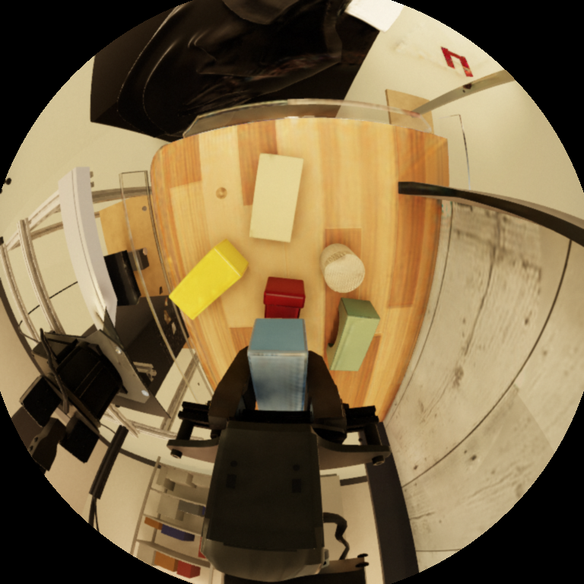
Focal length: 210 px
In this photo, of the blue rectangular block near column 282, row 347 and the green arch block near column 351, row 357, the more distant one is the green arch block.
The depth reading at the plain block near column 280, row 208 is 0.135 m.
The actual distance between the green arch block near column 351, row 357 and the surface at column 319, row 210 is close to 0.123 m.
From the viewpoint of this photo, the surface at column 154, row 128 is 0.207 m away.
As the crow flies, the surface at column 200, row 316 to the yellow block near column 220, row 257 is 0.082 m.
